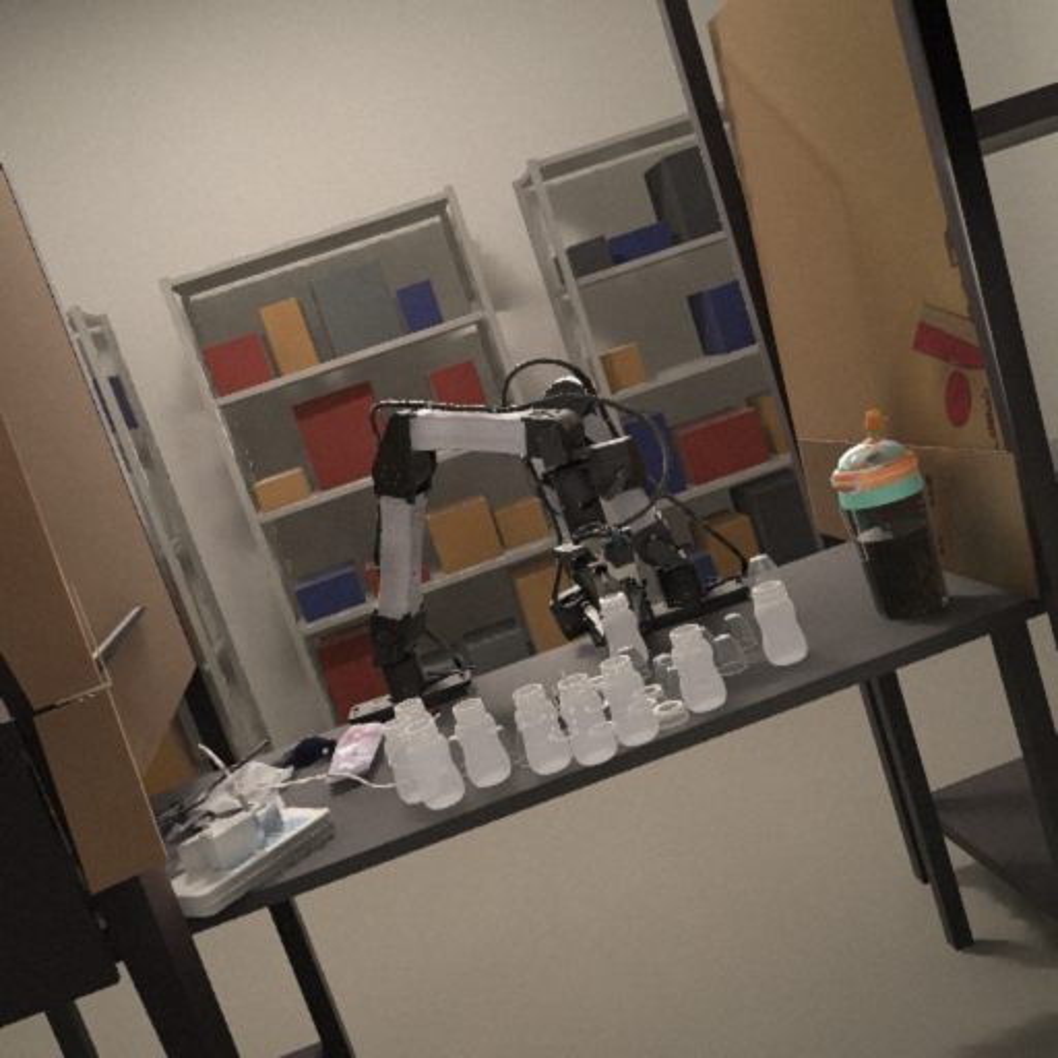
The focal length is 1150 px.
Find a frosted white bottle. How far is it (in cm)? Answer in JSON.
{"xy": [780, 618], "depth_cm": 143.8}
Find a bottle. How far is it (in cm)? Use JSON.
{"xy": [631, 709], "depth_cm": 134.6}
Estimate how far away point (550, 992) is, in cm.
228.4
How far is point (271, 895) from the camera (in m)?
1.32
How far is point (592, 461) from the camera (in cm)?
157.5
